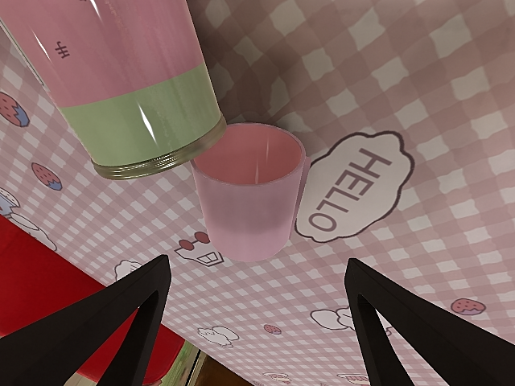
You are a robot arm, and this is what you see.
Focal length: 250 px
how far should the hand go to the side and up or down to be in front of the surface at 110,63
5.0 cm left, then 8.0 cm up
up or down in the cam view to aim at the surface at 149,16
Up
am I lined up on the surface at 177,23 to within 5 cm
No
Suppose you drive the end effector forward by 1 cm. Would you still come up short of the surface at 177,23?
Yes
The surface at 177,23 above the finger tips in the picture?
Yes
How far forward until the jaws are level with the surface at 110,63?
About 0.9 cm
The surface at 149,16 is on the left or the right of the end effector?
Left
